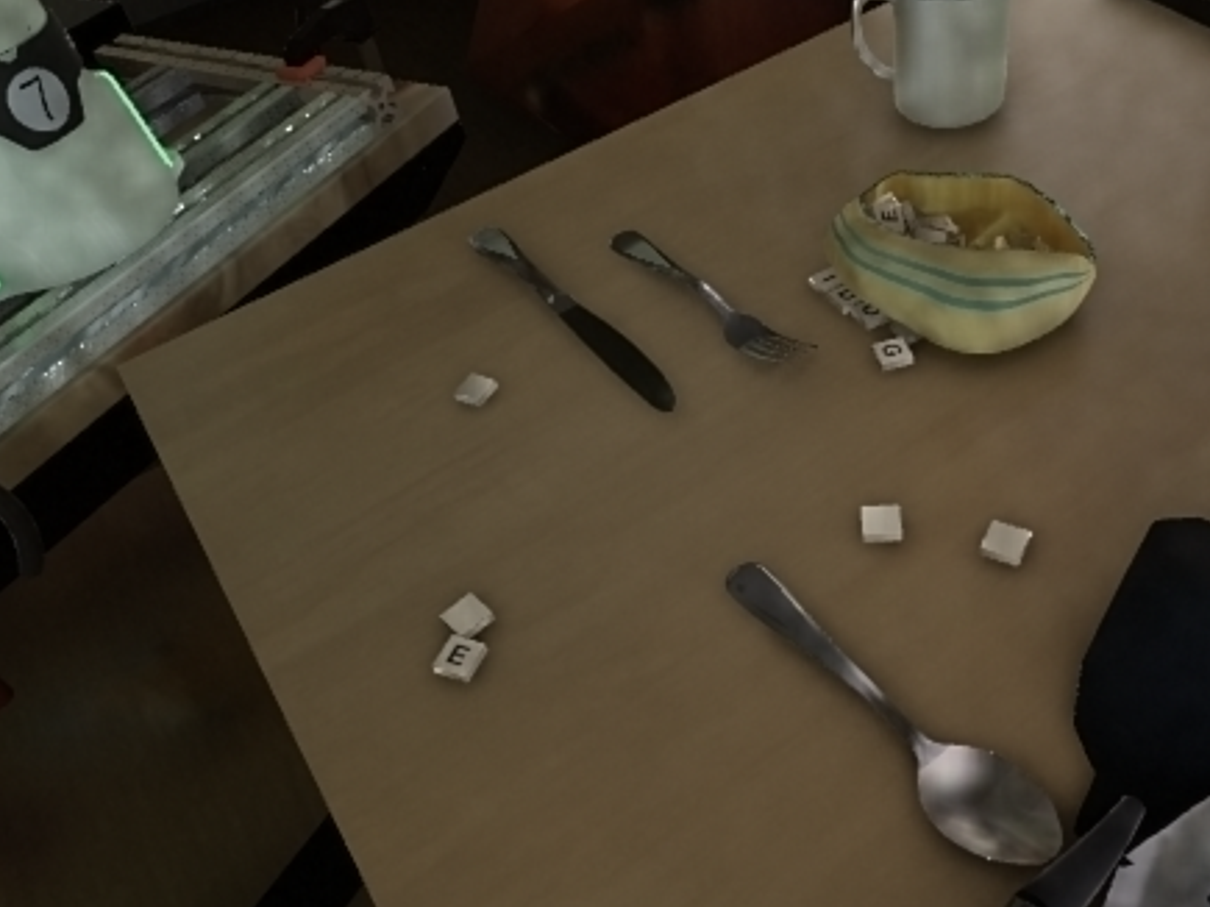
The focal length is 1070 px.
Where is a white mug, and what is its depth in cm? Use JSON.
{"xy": [958, 40], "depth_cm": 73.6}
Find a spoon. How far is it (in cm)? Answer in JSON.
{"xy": [949, 791], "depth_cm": 42.8}
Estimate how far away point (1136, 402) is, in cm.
56.9
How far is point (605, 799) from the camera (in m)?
0.447
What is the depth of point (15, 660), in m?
1.523
